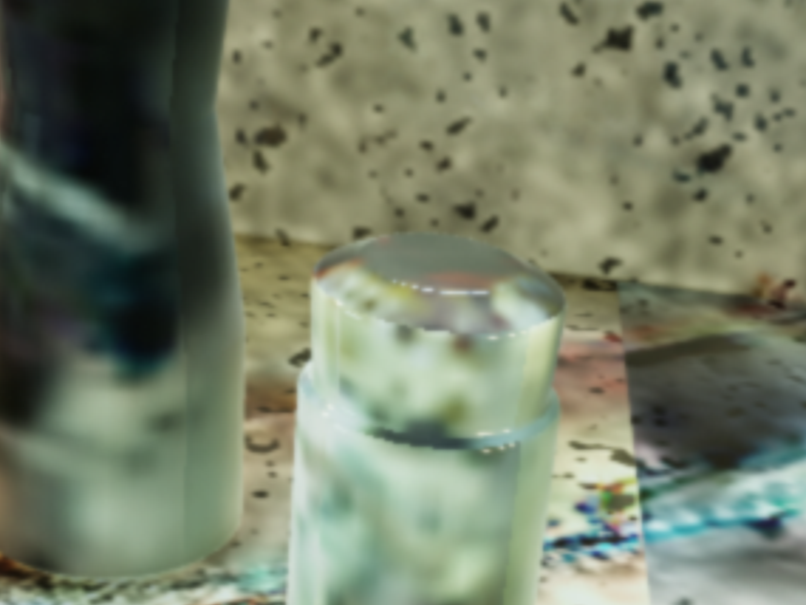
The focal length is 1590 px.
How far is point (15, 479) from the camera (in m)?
0.301
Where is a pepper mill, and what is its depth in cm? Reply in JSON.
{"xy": [74, 484], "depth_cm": 29.9}
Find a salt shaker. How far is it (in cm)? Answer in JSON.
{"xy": [436, 431], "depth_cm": 25.3}
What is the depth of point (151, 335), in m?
0.290
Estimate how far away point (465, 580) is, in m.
0.265
